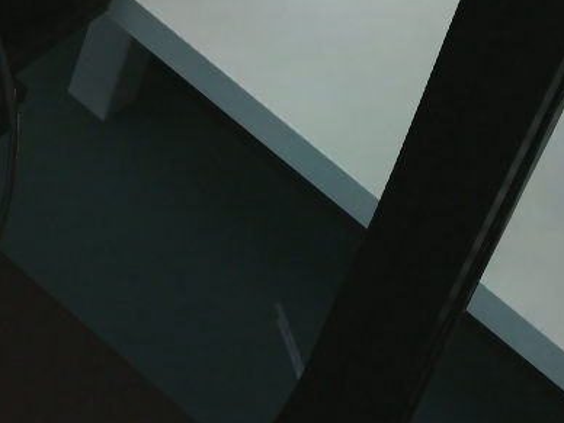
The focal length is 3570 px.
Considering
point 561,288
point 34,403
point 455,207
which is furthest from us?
point 561,288

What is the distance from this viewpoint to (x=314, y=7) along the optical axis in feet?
6.111

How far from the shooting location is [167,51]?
1839 mm

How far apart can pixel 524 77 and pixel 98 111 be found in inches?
55.22

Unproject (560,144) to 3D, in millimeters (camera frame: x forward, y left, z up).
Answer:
(1847, -144, 35)

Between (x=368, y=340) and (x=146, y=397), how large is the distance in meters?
0.182

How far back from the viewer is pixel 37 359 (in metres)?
1.691

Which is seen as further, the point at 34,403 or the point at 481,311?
the point at 481,311

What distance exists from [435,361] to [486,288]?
0.781ft

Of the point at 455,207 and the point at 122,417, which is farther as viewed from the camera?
the point at 122,417

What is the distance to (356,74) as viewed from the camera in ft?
6.039

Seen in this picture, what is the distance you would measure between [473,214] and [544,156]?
392 mm

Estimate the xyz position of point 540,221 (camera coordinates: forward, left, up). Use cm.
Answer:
(181.0, -13.1, -0.5)

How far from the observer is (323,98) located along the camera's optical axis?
182.5 cm

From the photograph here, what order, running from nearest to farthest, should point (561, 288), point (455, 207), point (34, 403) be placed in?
point (455, 207) → point (34, 403) → point (561, 288)

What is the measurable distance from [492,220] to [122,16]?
1.429 ft

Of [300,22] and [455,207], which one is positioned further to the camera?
[300,22]

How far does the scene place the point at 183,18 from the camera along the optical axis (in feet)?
6.018

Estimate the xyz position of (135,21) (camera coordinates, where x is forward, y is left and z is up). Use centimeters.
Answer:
(184.2, 7.5, 9.8)

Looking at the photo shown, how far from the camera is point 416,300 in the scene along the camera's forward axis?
150.3cm

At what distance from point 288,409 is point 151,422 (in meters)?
0.107

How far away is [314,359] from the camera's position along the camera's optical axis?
5.148 ft

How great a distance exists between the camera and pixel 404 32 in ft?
6.129
